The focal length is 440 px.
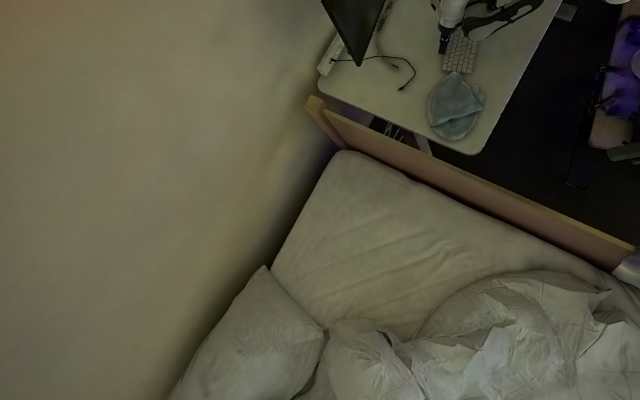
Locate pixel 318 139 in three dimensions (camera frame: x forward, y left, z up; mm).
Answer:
(2135, 8, 295)

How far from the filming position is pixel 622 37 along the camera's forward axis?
163.8cm

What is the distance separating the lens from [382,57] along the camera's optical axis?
5.687ft

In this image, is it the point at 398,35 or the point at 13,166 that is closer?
the point at 13,166

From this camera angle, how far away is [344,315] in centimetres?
187.9

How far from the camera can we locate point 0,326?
45.24 inches

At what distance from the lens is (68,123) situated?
1.043 meters

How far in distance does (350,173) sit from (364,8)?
0.760 meters

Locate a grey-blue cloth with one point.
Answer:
[448, 110]

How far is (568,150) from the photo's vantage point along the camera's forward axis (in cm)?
230.4

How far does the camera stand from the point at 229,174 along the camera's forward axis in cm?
166.5

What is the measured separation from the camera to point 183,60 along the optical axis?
1235mm

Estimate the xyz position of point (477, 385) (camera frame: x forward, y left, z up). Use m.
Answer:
(1.579, -0.577, -0.678)

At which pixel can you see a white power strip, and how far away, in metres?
(334, 52), 1.767 metres

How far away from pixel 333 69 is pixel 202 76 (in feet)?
2.194

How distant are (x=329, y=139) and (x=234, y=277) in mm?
828

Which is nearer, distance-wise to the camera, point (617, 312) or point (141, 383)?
point (617, 312)

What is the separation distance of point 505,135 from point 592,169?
18.64 inches

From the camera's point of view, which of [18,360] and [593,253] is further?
[593,253]

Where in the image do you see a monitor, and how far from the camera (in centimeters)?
(359, 9), 143.1 centimeters
